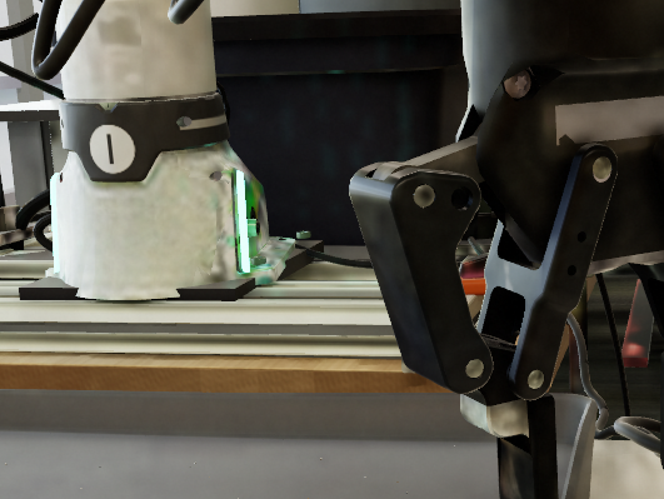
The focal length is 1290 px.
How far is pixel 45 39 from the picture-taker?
1.251ft

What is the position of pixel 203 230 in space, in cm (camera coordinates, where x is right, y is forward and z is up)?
(-9.2, 96.7, 1.3)

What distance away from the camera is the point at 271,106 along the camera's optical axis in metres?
1.164

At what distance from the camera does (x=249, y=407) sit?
2.355 feet

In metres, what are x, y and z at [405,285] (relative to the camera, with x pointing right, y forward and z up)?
(0.018, 0.323, -0.009)

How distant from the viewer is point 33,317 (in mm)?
985

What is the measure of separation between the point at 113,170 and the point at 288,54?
24.4cm

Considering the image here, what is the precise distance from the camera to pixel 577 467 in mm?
553

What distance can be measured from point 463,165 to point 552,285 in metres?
0.038

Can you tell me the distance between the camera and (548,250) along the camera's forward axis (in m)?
0.330

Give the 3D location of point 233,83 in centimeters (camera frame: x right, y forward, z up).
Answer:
(-8.4, 116.7, 14.3)

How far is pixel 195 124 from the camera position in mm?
961

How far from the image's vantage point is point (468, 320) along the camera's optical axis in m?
0.323

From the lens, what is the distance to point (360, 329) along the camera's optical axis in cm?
91.6
